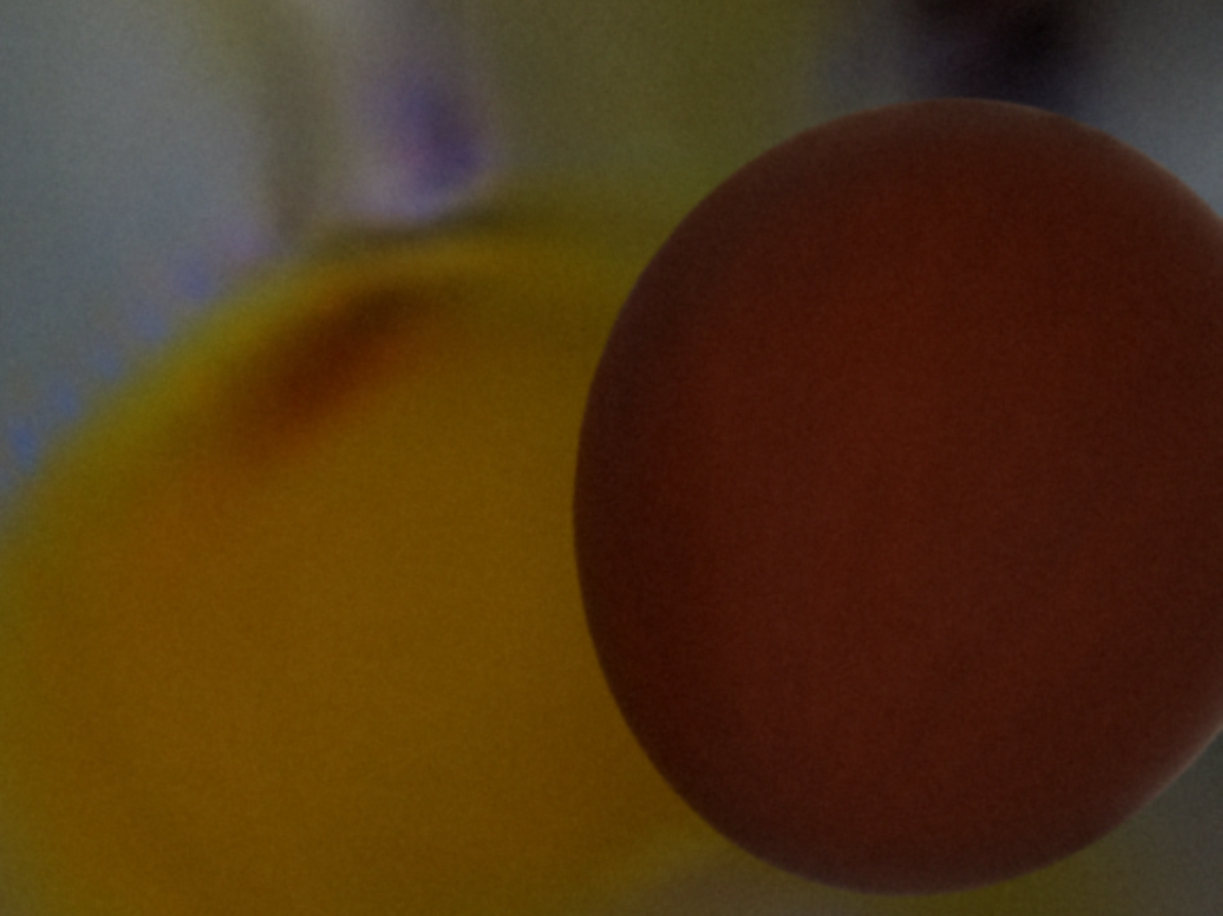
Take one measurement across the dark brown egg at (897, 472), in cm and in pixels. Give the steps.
Real span ≈ 5.2 cm
Opposite edges: (897, 103), (897, 896)
Span in the image = 896 - 103 = 793 px
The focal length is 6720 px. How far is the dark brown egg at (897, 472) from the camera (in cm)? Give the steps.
Distance = focal length × real span / span in the image = 6720 × 5.2 / 793 = 44.1 cm
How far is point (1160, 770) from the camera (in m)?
0.436
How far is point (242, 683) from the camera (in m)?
0.468
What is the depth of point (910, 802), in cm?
42.9
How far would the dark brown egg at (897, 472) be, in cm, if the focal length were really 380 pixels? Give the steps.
Distance = focal length × real span / span in the image = 380 × 5.2 / 793 = 2.5 cm
